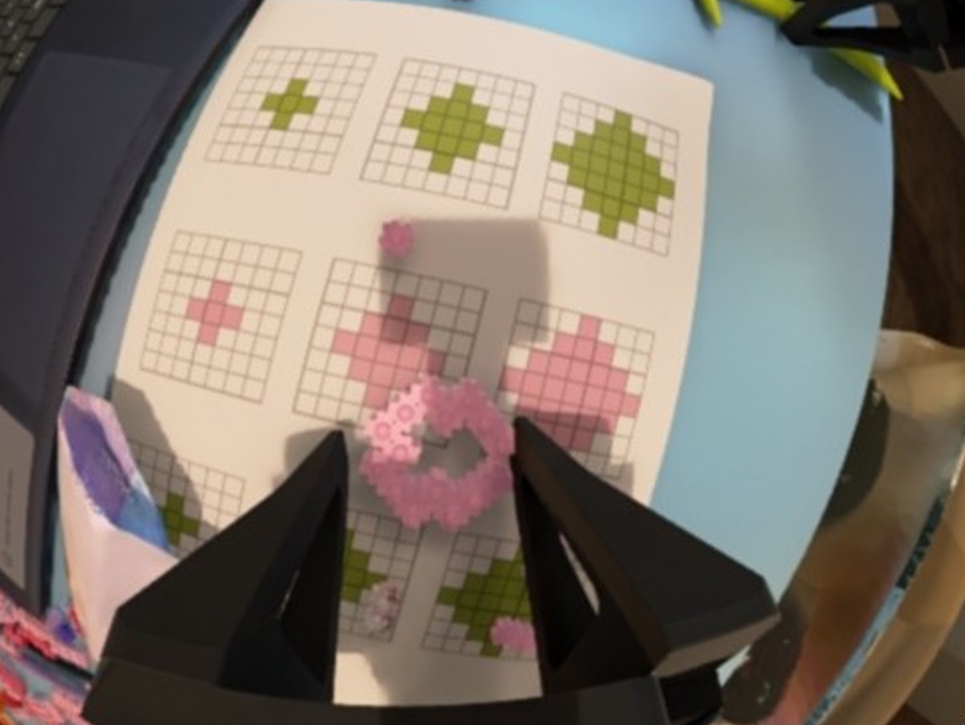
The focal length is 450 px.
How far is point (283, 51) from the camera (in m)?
0.120
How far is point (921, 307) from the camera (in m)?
0.883
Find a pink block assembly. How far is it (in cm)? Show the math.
Position in the image: (413, 509)
Edge pixels: (384, 495), (498, 408)
Size in pixels = sqrt((498 - 384)**2 + (495 - 408)**2) = 143 px
Actual size ~ 3.7 cm
Distance from the camera = focal length * actual size / size in pixels = 450 * 3.7 / 143 = 11.6 cm
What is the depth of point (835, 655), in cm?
9.4
